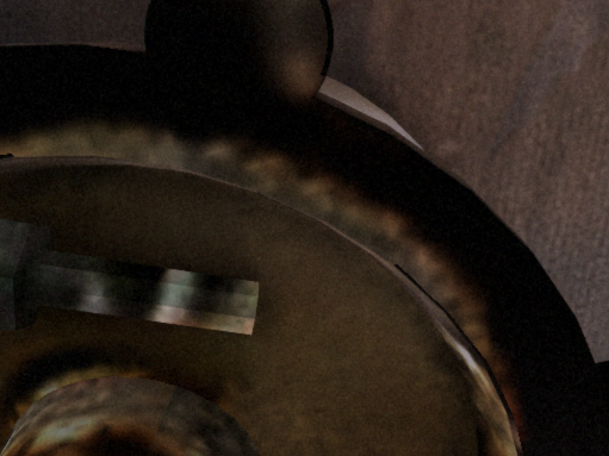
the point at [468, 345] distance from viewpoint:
9.4 centimeters
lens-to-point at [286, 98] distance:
8.0 centimeters
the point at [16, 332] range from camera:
11.1 centimeters
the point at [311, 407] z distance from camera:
11.4 centimeters
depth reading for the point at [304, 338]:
10.9 centimeters
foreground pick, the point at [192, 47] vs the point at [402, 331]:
the point at [192, 47]
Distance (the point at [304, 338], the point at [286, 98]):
4.8 centimeters
